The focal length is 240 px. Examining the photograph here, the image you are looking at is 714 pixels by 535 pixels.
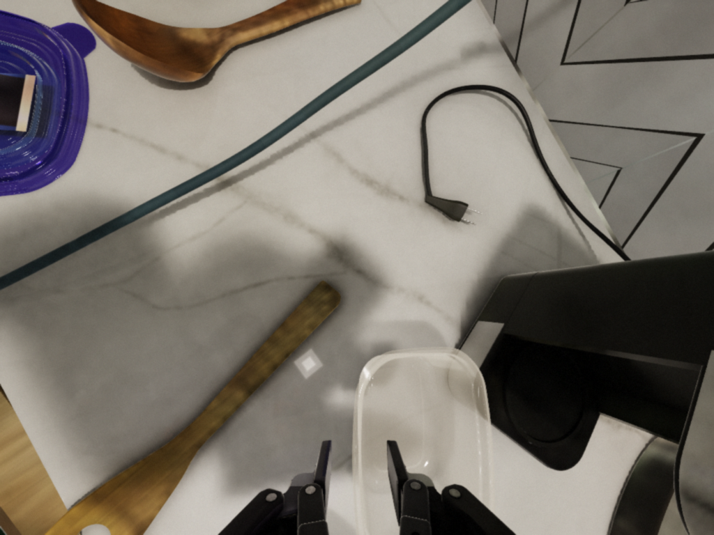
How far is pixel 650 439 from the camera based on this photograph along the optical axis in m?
0.309

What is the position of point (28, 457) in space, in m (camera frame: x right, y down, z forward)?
(-0.447, 0.258, 0.332)

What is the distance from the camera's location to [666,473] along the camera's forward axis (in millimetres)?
275

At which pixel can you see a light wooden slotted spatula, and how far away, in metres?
[125, 493], 0.188 metres

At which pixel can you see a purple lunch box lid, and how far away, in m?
[67, 42], 0.224 m

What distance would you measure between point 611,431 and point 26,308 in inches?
24.01

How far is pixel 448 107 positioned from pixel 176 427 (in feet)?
1.465

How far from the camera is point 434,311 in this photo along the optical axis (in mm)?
270

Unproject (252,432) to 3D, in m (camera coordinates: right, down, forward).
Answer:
(-0.094, 0.149, 0.219)

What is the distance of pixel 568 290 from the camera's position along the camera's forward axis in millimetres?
203

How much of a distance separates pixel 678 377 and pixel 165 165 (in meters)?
0.468

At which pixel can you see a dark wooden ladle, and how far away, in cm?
[127, 29], 21.6 cm

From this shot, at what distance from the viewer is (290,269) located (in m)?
0.244

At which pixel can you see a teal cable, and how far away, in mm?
(442, 16), 150 mm

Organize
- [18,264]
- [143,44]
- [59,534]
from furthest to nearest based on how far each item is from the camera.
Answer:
1. [143,44]
2. [18,264]
3. [59,534]

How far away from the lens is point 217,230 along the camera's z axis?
235mm

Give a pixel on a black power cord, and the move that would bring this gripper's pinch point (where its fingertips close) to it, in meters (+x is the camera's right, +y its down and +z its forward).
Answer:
(453, 208), offset (0.106, -0.192, 0.113)

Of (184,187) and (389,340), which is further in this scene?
(389,340)

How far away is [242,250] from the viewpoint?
23.7 centimetres

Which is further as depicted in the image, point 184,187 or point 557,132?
point 557,132

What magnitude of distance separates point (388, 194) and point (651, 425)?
312 millimetres

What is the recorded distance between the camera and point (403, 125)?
0.962ft
